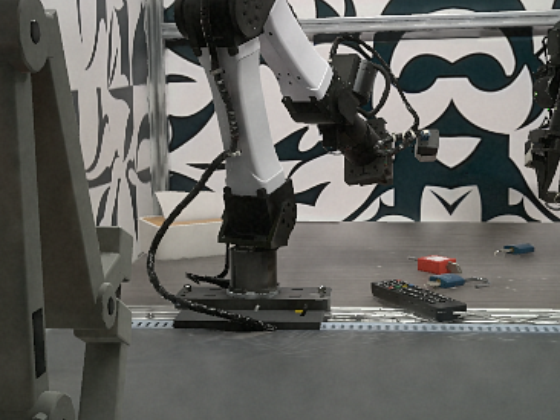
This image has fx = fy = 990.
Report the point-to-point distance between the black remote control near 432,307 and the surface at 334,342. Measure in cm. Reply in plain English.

~15.6 centimeters

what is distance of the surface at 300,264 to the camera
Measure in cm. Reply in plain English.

Approximately 159.5 centimeters.

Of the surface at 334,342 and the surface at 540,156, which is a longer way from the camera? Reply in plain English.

The surface at 540,156 sits farther back.

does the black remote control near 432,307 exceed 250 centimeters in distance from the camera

no

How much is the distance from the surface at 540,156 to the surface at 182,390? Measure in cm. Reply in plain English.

It's about 80.5 centimeters.

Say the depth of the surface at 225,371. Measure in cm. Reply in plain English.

Looks like 103.5 centimeters.

